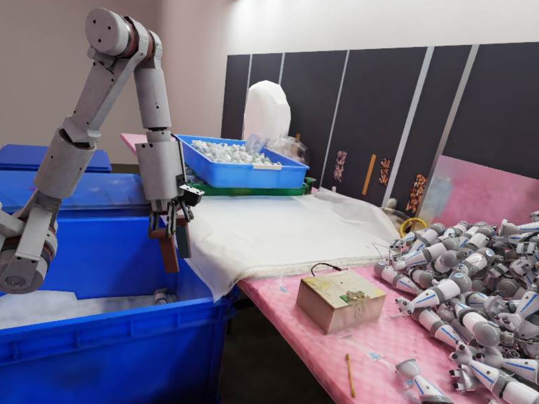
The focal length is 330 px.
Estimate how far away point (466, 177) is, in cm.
86.5
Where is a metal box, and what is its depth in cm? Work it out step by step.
Location: (359, 302)
Opposite edges: (301, 309), (386, 293)
Apparent size = sqrt((386 - 301)^2 + (309 - 293)^2) = 86 px
Real size: about 15.0 cm
Depth = focal length * real size / apparent size = 330 * 15.0 / 86 = 57.6 cm
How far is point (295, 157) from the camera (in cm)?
139.8
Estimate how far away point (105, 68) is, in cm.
42.2
